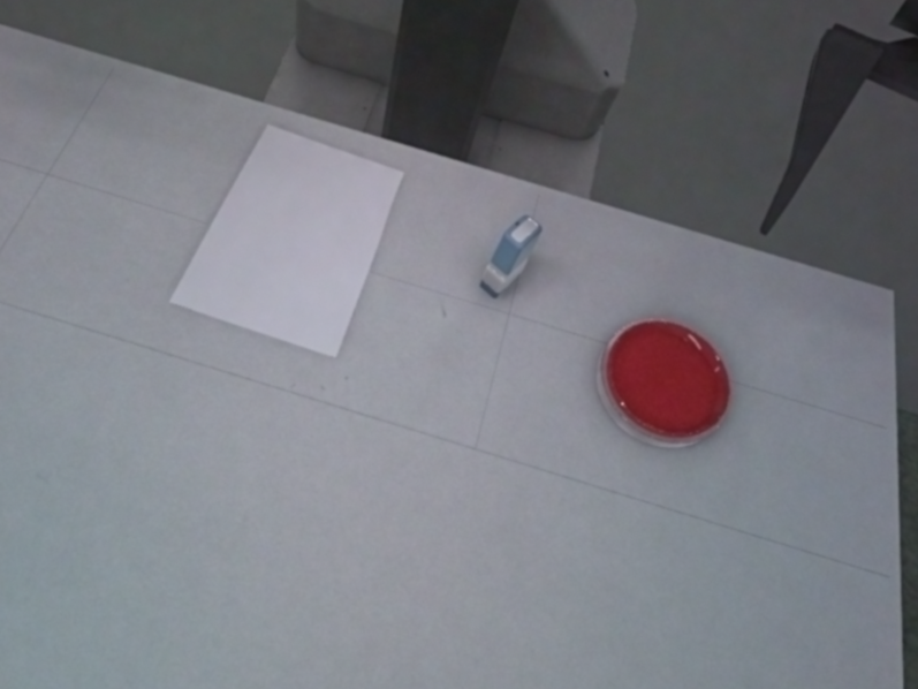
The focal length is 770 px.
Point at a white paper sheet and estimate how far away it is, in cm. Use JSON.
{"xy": [303, 251], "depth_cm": 48.3}
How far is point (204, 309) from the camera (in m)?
0.458
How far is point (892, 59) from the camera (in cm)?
30.9
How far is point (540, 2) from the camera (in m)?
1.013
